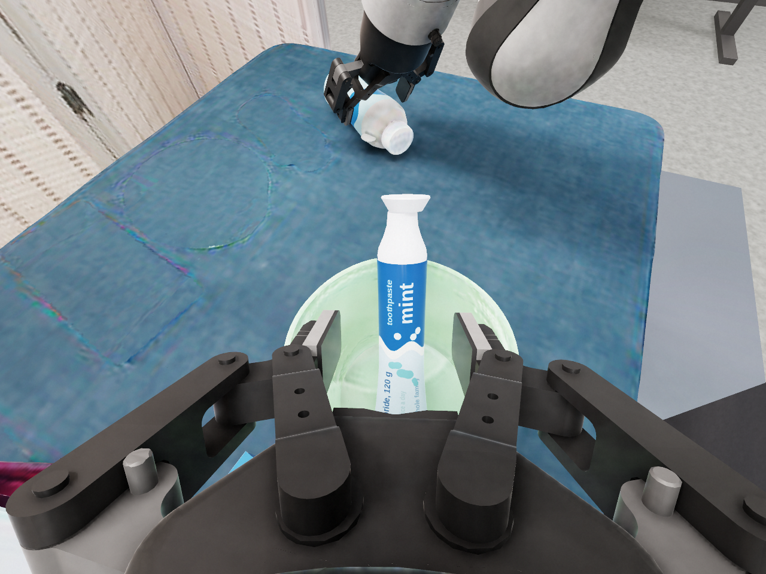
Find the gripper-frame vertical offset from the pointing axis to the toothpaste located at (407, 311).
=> Down by 2.0 cm.
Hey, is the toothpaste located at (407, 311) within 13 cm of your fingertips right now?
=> Yes.
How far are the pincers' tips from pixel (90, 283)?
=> 41.9 cm.
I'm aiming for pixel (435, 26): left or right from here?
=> Right.
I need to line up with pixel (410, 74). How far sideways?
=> Right by 1.3 cm.
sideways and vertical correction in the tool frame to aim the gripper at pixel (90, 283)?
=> Left by 34.7 cm / down by 5.0 cm.
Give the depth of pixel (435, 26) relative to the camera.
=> 31.8 cm.
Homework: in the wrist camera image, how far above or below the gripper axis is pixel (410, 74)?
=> Up by 18.3 cm.
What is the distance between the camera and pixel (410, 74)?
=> 42.8 cm.
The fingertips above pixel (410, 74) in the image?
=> No.
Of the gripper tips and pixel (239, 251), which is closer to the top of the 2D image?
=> Pixel (239, 251).
